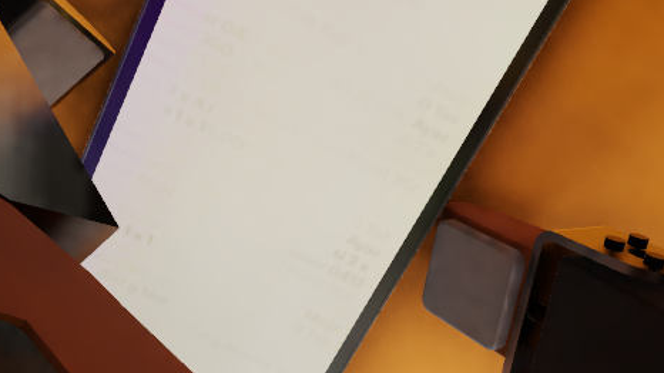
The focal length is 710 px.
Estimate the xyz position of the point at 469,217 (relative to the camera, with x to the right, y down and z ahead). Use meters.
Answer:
(0.031, 0.007, 0.161)

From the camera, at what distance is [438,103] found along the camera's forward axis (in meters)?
0.156

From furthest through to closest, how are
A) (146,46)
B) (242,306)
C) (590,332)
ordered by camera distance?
(242,306)
(146,46)
(590,332)

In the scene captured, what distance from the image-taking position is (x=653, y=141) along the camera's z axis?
0.548 feet

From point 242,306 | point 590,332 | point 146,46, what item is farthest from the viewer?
point 242,306

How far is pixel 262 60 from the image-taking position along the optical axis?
0.155 metres

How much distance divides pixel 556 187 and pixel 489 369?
0.179 ft

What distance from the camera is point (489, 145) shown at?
17.0 centimetres

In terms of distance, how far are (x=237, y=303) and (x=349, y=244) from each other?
1.28 inches

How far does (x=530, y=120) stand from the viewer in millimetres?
167

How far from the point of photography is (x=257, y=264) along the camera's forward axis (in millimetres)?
173

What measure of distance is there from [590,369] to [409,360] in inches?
2.67

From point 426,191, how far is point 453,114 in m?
0.019

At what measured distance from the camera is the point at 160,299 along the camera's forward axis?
0.584 feet

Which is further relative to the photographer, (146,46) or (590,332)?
(146,46)

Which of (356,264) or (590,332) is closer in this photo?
(590,332)

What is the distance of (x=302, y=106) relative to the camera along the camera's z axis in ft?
0.518

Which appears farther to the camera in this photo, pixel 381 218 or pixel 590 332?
pixel 381 218

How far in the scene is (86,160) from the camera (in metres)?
0.166

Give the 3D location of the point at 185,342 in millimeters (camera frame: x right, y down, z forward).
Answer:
(-37, 40, 182)

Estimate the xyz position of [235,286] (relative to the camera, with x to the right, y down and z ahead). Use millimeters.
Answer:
(-24, 25, 175)

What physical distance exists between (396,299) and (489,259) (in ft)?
0.142

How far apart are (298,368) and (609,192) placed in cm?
8.9
